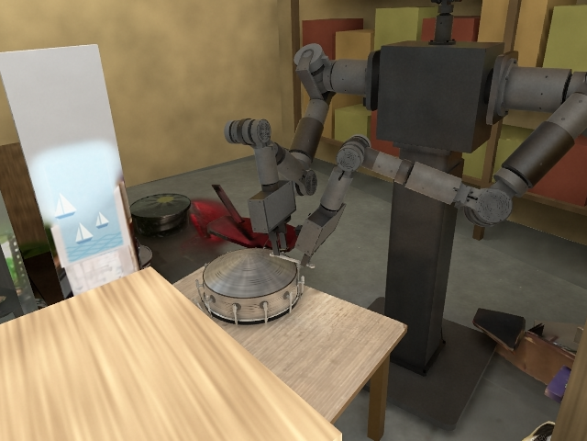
Operator: Which one's nearer, the spot at pixel [482, 15] or the drum at [263, 285]?
Robot: drum at [263, 285]
Operator: what is distance of the spot at pixel [429, 113] to the camera
Use m. Number only.
Robot: 1.22
Operator: Which sits further from the lens, the spot at pixel [401, 37] or the spot at pixel [380, 319]?
Robot: spot at pixel [401, 37]
Operator: Tell me if the spot at pixel [512, 78] is nearer to the camera than 0.46 metres.
Robot: no
Operator: how far away is the spot at pixel [11, 293] from the camera in this shot
Use m. Number only.
Robot: 1.28
Operator: Depth estimate for the spot at pixel [313, 52], please. Use m. Number only.
Robot: 1.39
Operator: Determine the distance from the drum at [263, 285] to the spot at pixel [313, 52]. Use m. Number only.
Robot: 0.71
